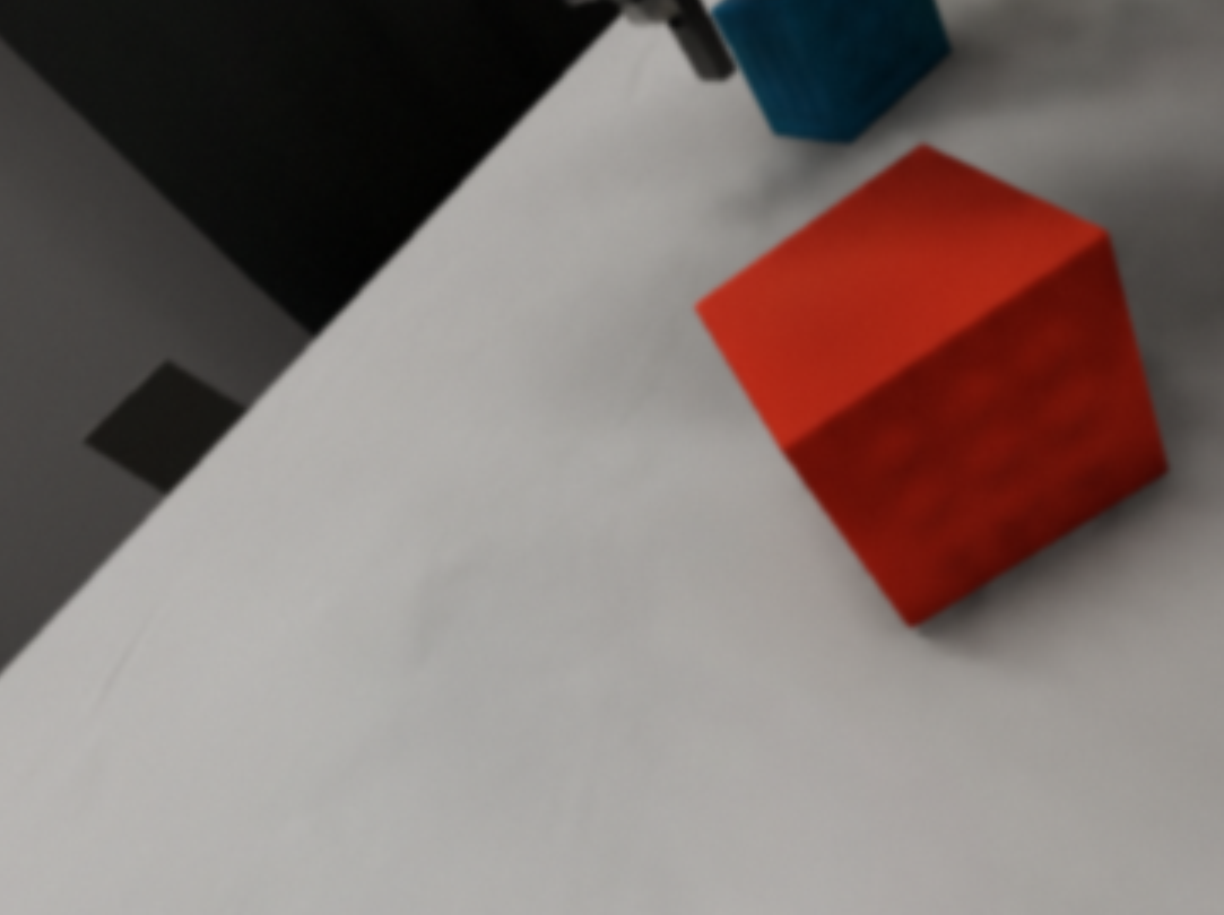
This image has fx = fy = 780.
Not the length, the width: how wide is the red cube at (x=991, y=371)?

Best guess: 5.3 centimetres.

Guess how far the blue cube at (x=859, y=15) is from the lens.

Estimated at 26.7 centimetres.

